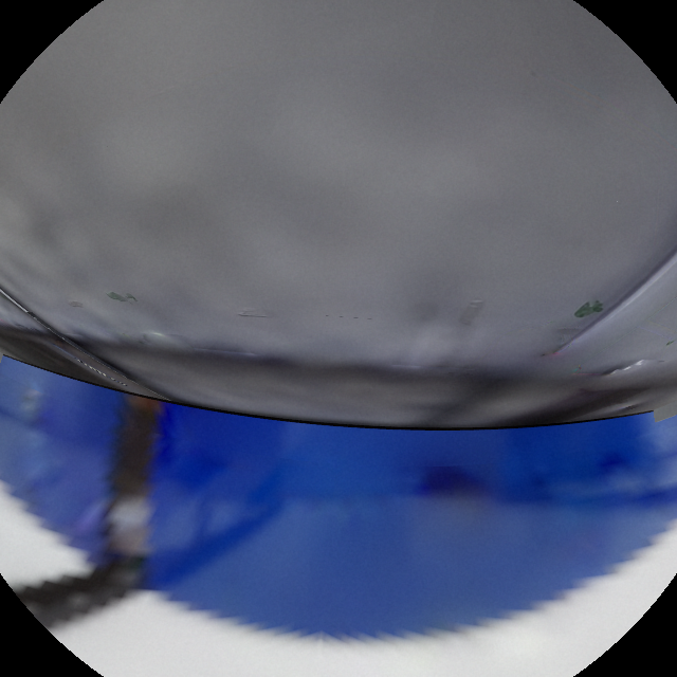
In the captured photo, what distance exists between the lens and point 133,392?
3.925 feet

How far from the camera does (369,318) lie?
348mm

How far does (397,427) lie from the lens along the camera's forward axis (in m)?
1.161

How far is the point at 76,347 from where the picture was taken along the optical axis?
606 millimetres

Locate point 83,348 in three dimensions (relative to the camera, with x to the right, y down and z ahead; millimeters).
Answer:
(-762, 30, 605)

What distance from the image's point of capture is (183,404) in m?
1.185

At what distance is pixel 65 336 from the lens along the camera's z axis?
53.3cm

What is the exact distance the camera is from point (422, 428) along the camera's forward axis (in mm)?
1158

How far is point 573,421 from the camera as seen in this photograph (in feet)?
3.730

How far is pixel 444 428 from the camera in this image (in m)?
1.155
